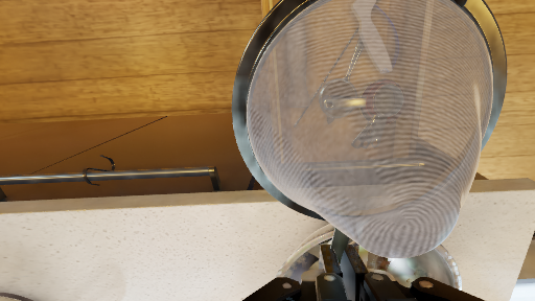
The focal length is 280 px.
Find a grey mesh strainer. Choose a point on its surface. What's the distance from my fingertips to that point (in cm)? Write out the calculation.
Where the fingertips would meet: at (334, 261), depth: about 16.7 cm
Grey mesh strainer: at (396, 159), depth: about 5.7 cm
Forward = object depth - fingertip depth = 5.7 - 16.7 = -11.0 cm
Right of the fingertips: about -0.3 cm
Down from the fingertips: about -4.6 cm
Total distance = sqrt(forward^2 + right^2 + down^2) = sqrt((-11.0)^2 + (-0.3)^2 + (-4.6)^2) = 11.9 cm
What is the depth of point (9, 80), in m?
1.123
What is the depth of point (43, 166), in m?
0.560
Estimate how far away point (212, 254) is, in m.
0.364
